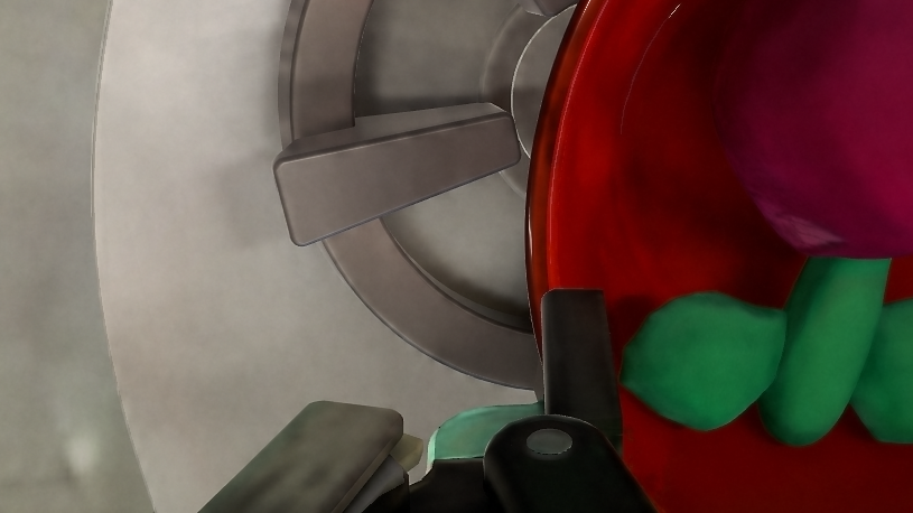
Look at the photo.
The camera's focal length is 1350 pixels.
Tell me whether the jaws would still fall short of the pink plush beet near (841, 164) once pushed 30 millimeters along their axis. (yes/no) yes
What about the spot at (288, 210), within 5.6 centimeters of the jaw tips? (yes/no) no
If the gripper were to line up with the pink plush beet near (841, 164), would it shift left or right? right
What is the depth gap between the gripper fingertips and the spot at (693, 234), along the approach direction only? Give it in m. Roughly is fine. 0.10
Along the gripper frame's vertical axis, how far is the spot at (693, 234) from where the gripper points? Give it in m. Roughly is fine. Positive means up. -0.02
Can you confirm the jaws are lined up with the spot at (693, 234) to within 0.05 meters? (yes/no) yes
